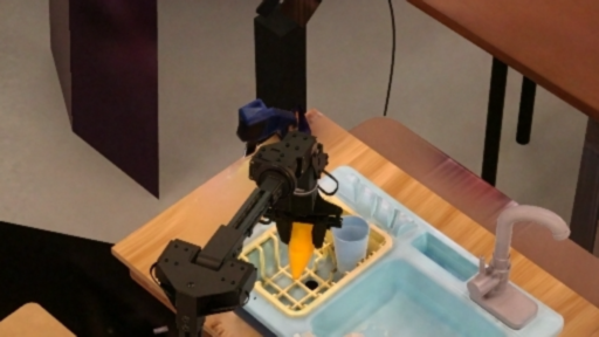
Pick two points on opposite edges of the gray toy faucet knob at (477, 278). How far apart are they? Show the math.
Actual size ≈ 3.9 cm
Endpoints: (466, 287), (491, 268)
Size in the image = √((491 − 466)² + (287 − 268)²) = 31 px
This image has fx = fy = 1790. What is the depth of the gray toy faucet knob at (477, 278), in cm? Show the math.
Depth = focal length × actual size / size in the image = 1790 × 3.9 / 31 = 225.2 cm
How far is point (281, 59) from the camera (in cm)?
316.1
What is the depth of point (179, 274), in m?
1.92
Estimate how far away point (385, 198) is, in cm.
238.3
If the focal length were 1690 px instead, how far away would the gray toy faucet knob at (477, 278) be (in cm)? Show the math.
Depth = focal length × actual size / size in the image = 1690 × 3.9 / 31 = 212.6 cm
